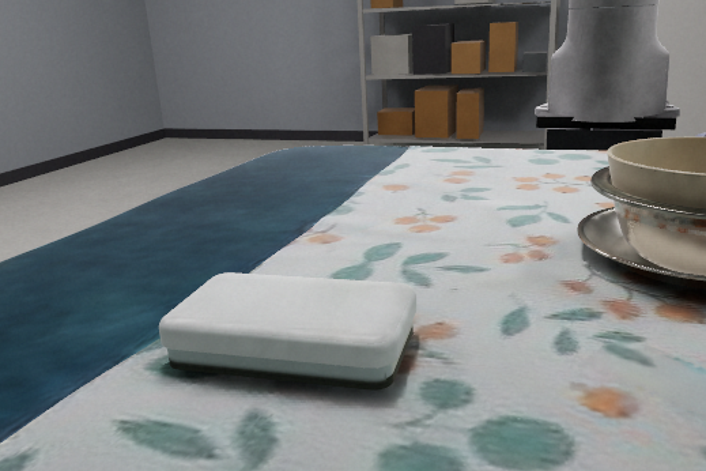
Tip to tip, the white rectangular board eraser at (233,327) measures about 11 cm.
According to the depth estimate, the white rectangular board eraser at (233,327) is 26 cm from the camera.
